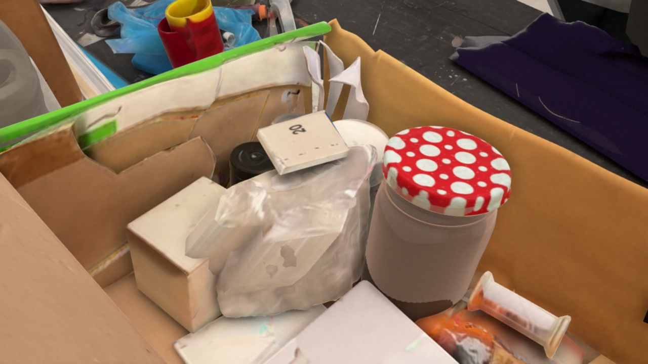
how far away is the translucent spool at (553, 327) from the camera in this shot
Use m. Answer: 0.266m
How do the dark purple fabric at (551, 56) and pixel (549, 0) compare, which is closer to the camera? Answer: The dark purple fabric at (551, 56)
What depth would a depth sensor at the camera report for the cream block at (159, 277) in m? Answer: 0.273m
